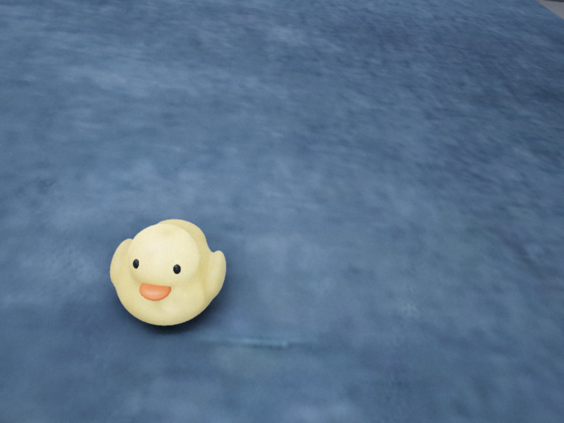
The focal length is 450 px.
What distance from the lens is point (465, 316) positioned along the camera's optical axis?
0.176 m

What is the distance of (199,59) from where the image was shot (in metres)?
0.315

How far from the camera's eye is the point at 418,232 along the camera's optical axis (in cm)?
20.9

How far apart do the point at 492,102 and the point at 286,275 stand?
0.234 meters

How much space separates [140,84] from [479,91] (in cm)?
24.1

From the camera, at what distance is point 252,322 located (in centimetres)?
16.1

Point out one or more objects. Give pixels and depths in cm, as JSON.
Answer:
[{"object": "yellow duck", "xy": [175, 261], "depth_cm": 13.5}]

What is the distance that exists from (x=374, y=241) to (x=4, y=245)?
0.149 m

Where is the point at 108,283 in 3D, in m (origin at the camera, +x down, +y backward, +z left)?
(0.026, -0.165, 0.063)

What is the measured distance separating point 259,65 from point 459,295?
0.213m

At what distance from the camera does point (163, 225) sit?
5.55 inches

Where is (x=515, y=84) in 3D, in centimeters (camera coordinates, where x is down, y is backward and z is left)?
(-10.0, -35.7, -18.4)

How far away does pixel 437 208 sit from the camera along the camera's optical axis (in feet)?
0.735

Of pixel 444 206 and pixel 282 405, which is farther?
pixel 444 206

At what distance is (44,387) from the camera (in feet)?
0.442

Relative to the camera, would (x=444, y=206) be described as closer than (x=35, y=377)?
No

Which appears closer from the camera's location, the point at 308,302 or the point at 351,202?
the point at 308,302

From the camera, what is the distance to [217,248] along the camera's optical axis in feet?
0.608
